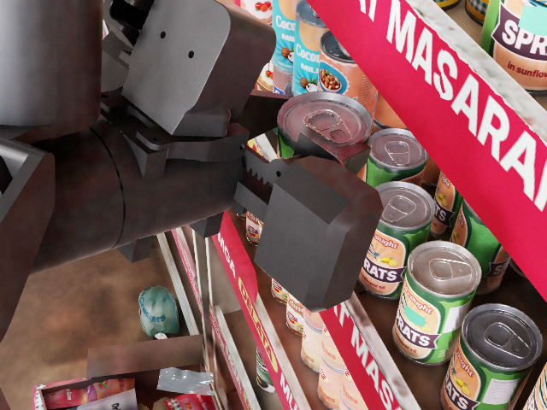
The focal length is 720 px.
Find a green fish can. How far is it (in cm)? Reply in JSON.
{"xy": [432, 336], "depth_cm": 54.4}
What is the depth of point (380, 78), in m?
0.413
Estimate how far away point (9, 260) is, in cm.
23.3
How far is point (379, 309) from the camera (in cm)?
61.0
